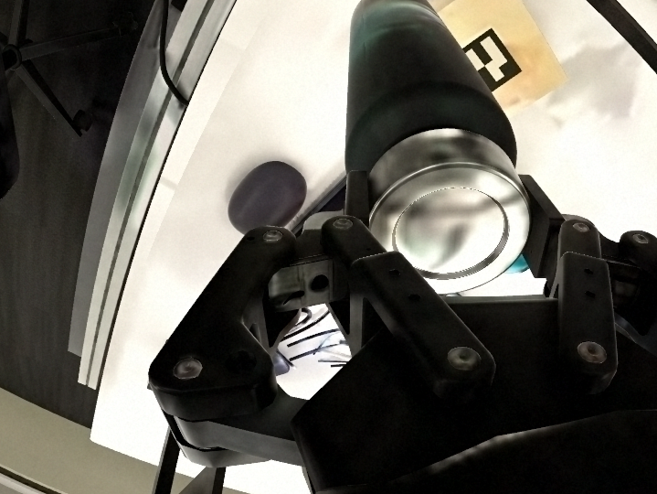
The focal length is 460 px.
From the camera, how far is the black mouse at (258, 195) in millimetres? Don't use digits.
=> five hundred thirty-four millimetres
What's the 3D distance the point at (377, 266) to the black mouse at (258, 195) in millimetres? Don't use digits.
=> four hundred fifty millimetres
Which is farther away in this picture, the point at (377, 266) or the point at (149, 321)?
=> the point at (149, 321)
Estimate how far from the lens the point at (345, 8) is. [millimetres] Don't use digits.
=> four hundred twenty millimetres
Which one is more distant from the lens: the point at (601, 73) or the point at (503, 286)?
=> the point at (503, 286)
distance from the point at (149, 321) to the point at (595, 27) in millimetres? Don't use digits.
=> seven hundred ninety-eight millimetres
